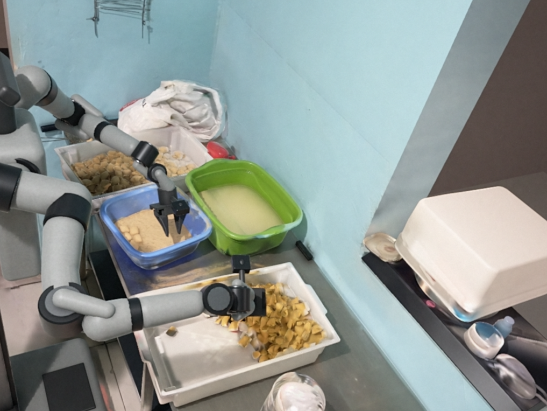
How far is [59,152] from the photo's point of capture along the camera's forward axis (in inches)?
66.64

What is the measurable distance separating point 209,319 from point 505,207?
85.3 centimetres

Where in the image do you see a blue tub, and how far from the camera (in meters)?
[110,208], 1.549 meters

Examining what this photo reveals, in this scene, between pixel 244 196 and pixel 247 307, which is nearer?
pixel 247 307

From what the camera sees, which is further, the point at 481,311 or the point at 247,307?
the point at 481,311

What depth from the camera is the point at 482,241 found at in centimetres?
116.3

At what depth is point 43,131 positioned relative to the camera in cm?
192.8

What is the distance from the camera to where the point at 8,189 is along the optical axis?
99.0cm

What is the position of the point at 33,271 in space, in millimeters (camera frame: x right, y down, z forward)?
(-619, 170, 1287)

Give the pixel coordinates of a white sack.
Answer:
(183, 108)

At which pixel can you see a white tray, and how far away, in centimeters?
(218,366), 130.2 centimeters

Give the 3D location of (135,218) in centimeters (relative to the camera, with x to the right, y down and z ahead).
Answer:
(-44.4, 4.3, 161.4)

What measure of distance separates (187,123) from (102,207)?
2.022 feet

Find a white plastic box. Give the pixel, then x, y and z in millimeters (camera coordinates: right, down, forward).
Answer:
[502,248], at (529, 98, 1160)

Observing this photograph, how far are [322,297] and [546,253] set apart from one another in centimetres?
65.2

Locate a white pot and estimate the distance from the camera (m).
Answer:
(491, 338), 1.231 m

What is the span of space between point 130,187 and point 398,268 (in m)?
0.882

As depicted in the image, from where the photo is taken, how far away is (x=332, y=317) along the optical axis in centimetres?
151.9

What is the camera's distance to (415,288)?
52.36 inches

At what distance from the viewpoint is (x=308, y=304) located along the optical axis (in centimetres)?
143.4

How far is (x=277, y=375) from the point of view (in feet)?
4.338
